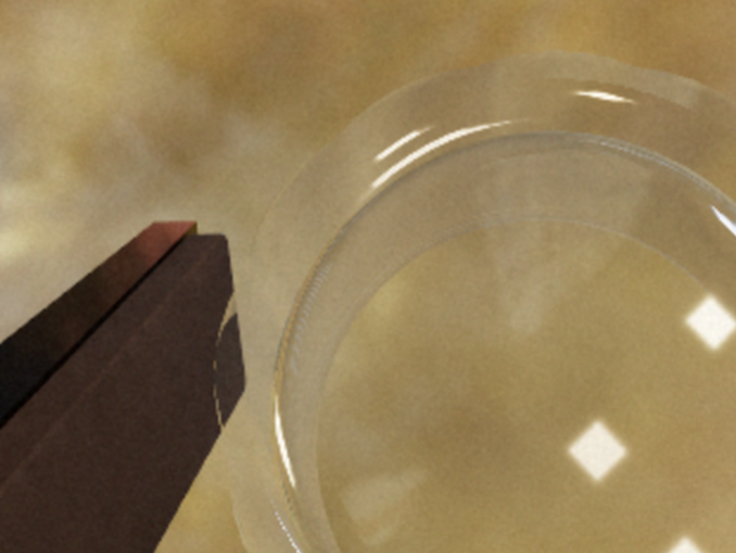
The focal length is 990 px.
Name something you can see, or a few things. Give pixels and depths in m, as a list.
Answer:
- clear drinking glass (623, 449): 0.075 m

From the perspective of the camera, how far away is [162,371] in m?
0.072

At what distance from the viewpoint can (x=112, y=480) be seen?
0.063 m

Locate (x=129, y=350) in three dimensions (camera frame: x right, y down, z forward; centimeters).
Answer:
(-1.5, 0.5, 6.6)

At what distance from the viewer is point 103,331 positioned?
0.068m

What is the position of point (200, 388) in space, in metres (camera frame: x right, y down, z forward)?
(-0.013, 0.009, 0.079)

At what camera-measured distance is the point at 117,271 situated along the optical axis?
7.7 cm

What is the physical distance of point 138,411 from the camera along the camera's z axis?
6.7 cm

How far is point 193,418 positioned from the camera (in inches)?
3.06

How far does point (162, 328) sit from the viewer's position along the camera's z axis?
7.2 centimetres

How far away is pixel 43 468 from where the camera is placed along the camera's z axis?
5.5 cm
